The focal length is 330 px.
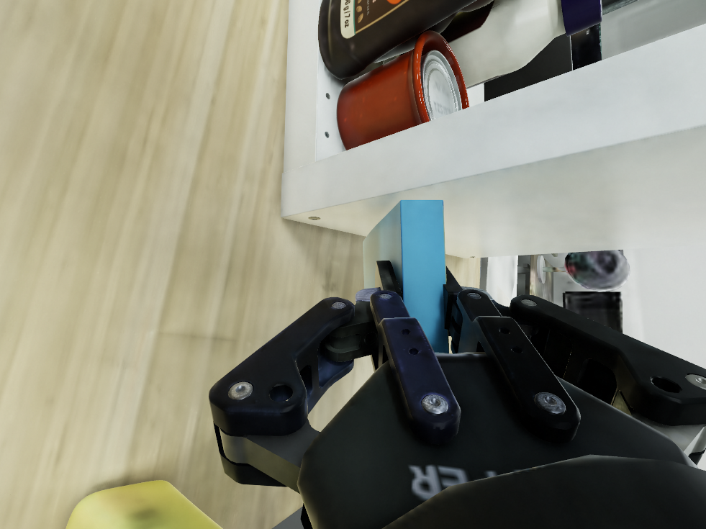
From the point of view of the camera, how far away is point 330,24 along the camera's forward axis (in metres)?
0.24

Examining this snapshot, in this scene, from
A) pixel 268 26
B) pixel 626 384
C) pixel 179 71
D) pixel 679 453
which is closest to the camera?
pixel 679 453

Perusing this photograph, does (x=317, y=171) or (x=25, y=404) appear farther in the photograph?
(x=317, y=171)

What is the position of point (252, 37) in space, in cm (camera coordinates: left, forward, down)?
(7.8, 25.3, -17.4)

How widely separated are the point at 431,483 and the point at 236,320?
19.7 cm

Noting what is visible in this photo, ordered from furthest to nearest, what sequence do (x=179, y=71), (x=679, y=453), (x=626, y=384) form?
1. (x=179, y=71)
2. (x=626, y=384)
3. (x=679, y=453)

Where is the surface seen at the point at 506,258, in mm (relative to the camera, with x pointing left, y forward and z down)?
(-430, 926, -16)

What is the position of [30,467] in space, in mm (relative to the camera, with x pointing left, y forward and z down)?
(147, 153, 92)

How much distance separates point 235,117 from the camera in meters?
0.24

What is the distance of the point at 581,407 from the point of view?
7.9 centimetres

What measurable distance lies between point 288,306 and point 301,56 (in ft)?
0.66

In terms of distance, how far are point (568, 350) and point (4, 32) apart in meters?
0.27

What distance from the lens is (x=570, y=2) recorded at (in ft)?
0.75

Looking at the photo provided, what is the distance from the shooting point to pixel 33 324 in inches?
6.11

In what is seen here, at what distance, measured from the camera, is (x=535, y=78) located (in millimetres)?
762

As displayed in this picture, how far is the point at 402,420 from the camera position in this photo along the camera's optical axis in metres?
0.08

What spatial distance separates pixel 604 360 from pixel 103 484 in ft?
0.77

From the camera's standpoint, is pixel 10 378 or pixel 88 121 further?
pixel 88 121

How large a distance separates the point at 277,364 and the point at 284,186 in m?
0.20

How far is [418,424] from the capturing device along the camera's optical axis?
0.225 feet

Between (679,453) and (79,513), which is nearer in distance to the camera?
(679,453)

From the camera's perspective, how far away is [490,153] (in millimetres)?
160

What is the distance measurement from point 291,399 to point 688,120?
6.35 inches
